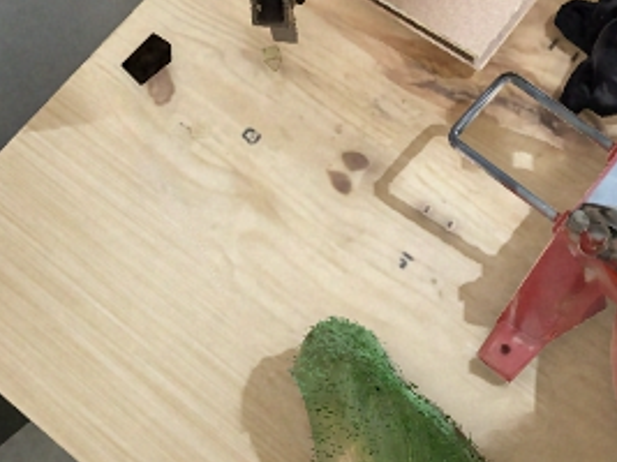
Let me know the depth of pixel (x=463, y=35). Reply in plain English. From the viewpoint of this photo, pixel (x=463, y=35) is 1049 mm away.
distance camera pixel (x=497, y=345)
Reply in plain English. The image puts pixel (x=497, y=345) at a depth of 968 mm.
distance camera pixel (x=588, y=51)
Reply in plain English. In this image, the depth of pixel (x=588, y=51) is roughly 1060 mm.
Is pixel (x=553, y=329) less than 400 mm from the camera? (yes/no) No
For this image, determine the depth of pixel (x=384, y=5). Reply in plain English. The camera depth at pixel (x=384, y=5) is 1088 mm.
